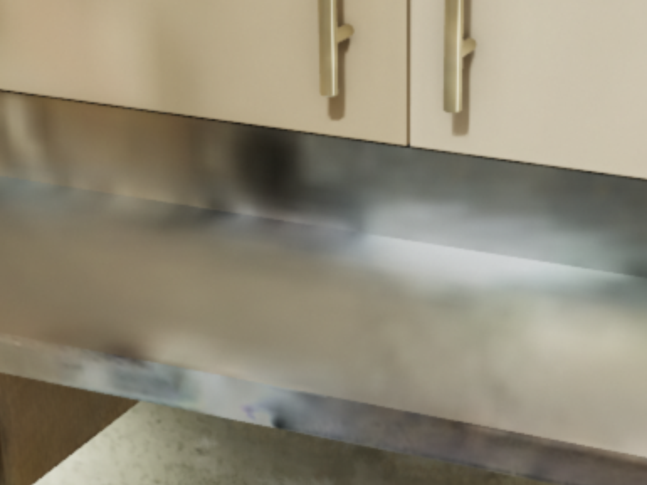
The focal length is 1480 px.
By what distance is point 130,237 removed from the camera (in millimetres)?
1098

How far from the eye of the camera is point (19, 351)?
1.04 m

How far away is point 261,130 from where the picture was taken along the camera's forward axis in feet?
3.50

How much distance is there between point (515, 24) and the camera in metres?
0.95

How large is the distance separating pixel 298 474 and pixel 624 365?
2.221ft

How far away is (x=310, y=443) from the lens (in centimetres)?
151.6

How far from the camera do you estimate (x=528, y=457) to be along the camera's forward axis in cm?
89.0

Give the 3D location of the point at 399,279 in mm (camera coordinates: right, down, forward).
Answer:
(52, 25, 1013)

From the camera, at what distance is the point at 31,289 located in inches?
42.17

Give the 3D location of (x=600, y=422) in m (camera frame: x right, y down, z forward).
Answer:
(0.167, 0.109, 0.882)

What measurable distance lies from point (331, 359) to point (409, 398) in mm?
65

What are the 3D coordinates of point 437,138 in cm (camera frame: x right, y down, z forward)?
(7.8, -7.1, 100.6)

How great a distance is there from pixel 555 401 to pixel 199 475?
29.97 inches

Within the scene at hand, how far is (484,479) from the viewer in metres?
1.44

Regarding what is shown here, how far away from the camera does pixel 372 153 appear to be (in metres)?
1.03
